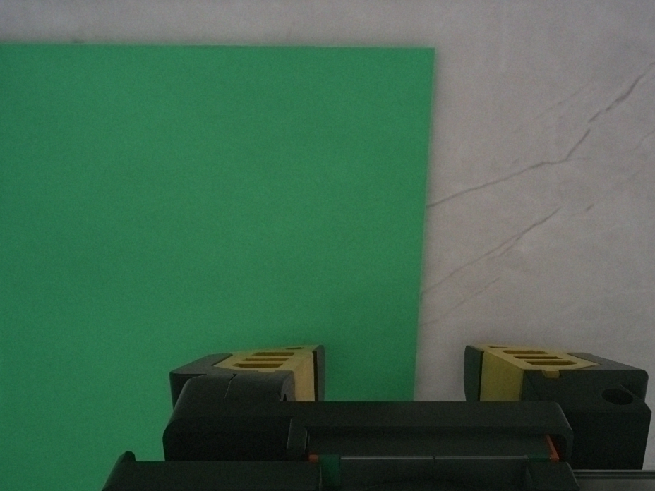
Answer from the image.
The alignment correction needed for point (519, 118) in the gripper's own frame is 3.3 cm to the right and 7.1 cm up.
In the wrist camera image, the vertical offset of point (449, 367) from the gripper's pointing line is 1.4 cm down.
For the fingers to line up with point (449, 367), the hand should shift 1.9 cm to the right.
Measured from the camera, point (519, 118) is 19.4 cm away.
